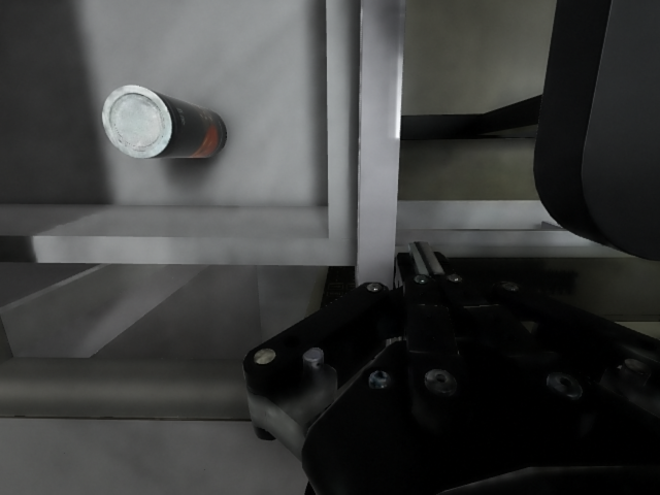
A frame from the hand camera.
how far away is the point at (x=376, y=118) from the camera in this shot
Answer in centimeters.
The camera is 13.5 centimeters from the point at (x=376, y=118).
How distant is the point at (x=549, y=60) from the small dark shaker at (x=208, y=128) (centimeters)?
23.0 centimeters
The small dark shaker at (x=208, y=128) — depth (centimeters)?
It's about 24.7 centimeters away.
